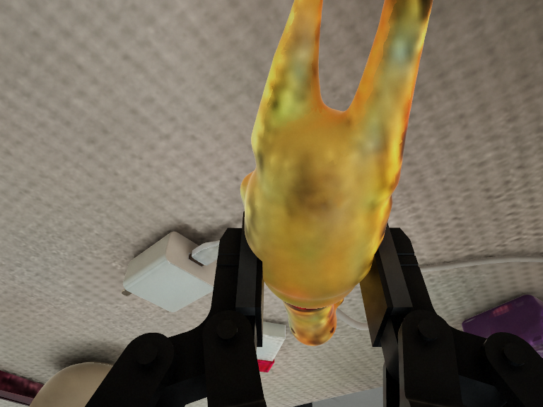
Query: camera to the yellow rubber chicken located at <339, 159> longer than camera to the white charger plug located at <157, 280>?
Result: No.
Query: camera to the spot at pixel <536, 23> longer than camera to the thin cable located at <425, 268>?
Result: No.
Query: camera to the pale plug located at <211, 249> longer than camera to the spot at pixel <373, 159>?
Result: Yes.
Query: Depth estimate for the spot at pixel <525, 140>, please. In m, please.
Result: 0.228 metres.
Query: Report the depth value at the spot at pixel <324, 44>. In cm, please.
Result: 19.0 centimetres.
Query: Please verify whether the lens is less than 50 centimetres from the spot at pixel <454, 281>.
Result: Yes.
